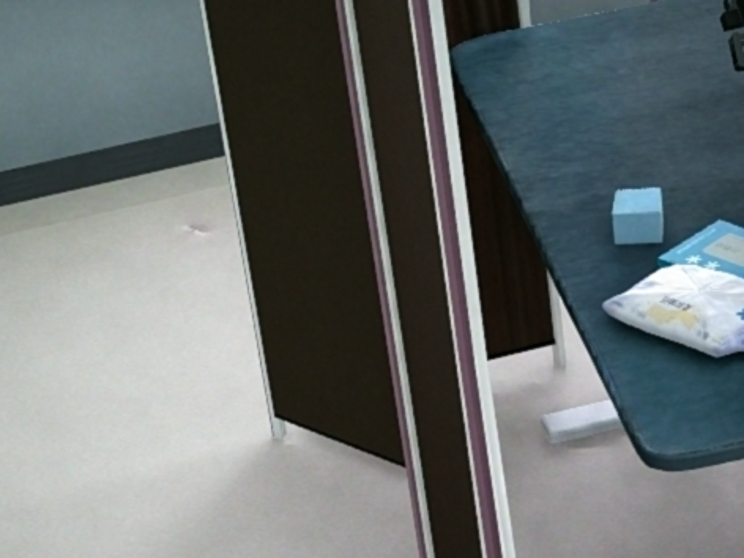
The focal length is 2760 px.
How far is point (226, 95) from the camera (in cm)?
485.7
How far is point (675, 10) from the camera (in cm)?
487.7
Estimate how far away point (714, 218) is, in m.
4.24
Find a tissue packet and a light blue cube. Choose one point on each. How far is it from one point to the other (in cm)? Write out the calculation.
Tissue packet: pixel (670, 292), depth ≈ 399.3 cm
Light blue cube: pixel (629, 215), depth ≈ 418.9 cm
Gap across the image ≈ 12.7 cm
Depth gap = 418.9 − 399.3 = 19.6 cm
Straight-line distance = √(gap across the image² + depth gap²) = √(12.7² + 19.6²) = 23.4 cm
